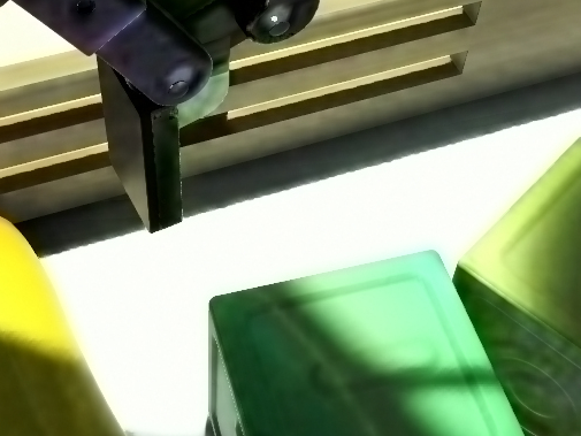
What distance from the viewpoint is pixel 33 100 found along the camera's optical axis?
25.4 cm

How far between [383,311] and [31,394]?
78 millimetres

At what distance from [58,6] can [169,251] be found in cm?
16.0

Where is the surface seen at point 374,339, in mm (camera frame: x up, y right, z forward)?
(-25, 17, 213)

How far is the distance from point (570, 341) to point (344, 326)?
47 millimetres

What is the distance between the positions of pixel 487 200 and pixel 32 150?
0.134m

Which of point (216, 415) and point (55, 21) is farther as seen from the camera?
point (216, 415)

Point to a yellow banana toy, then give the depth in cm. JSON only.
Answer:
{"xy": [50, 423], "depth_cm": 21.2}

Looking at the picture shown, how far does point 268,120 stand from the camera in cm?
29.9

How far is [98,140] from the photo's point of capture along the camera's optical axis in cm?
27.5

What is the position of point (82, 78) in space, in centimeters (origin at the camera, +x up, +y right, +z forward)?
(3.6, -5.3, 25.4)

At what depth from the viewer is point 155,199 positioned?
0.611 ft

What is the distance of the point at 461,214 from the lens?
302mm

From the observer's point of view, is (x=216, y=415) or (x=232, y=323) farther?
(x=216, y=415)

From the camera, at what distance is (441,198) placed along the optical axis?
30.5 centimetres

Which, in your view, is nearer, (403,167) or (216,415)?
(216,415)

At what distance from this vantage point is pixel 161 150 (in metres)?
0.175

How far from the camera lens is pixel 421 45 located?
0.973 feet
